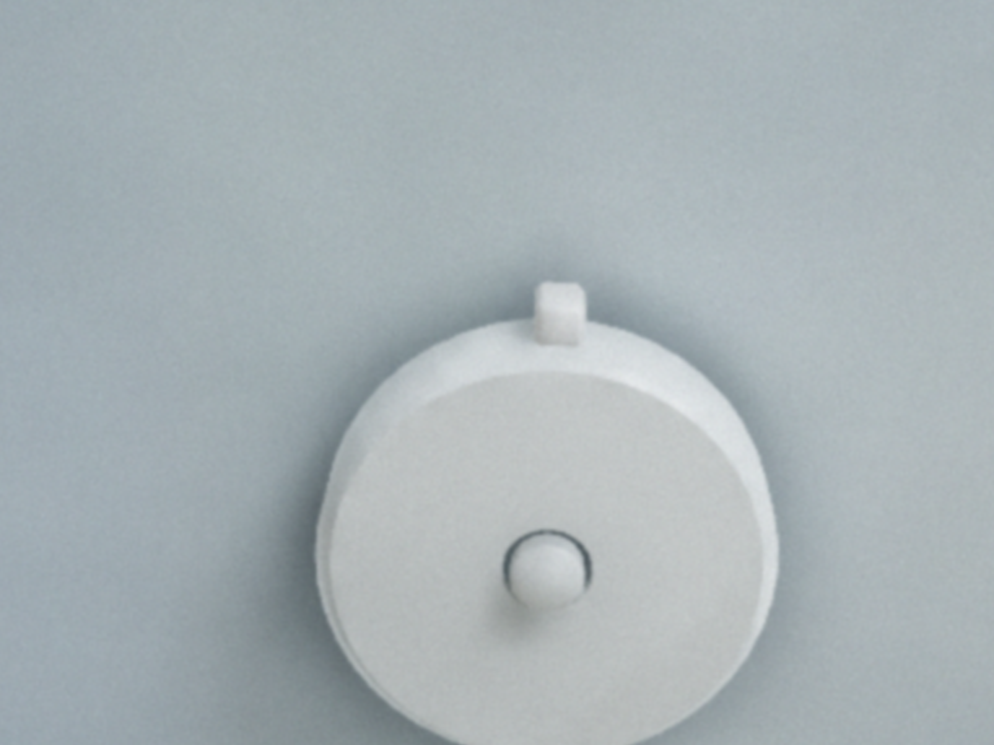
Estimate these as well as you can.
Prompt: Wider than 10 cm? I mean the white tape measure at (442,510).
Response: no

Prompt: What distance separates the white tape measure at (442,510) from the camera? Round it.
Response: approx. 22 cm

